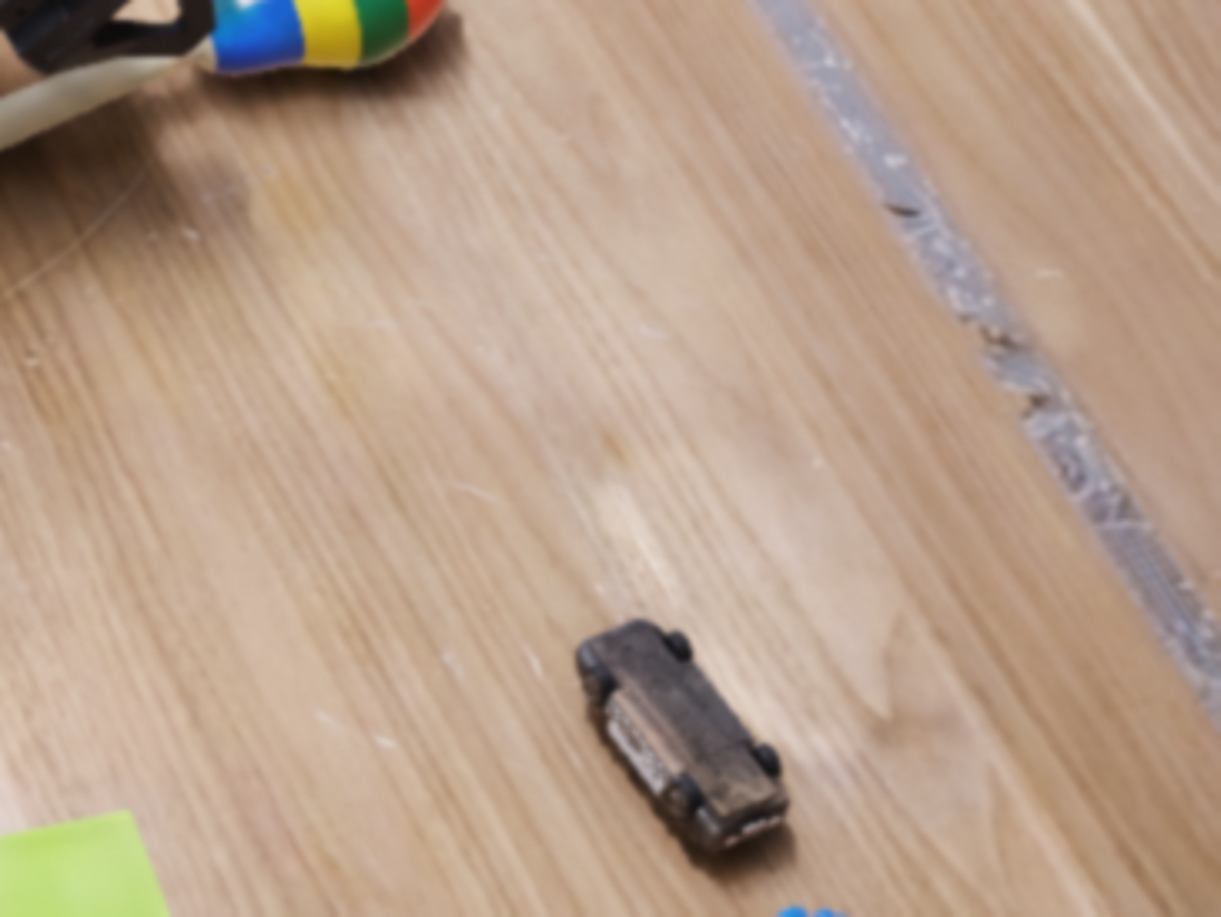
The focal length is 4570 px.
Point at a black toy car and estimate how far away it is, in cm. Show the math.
Location: (724, 804)
Edges: (605, 631), (758, 831)
Size in pixels = sqrt((758 - 605)^2 + (831 - 631)^2) = 252 px
True size ≈ 7.2 cm
Distance = focal length * true size / size in pixels = 4570 * 7.2 / 252 = 130.6 cm
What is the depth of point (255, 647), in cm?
130.3
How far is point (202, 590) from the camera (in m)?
1.315
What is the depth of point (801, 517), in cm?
135.5
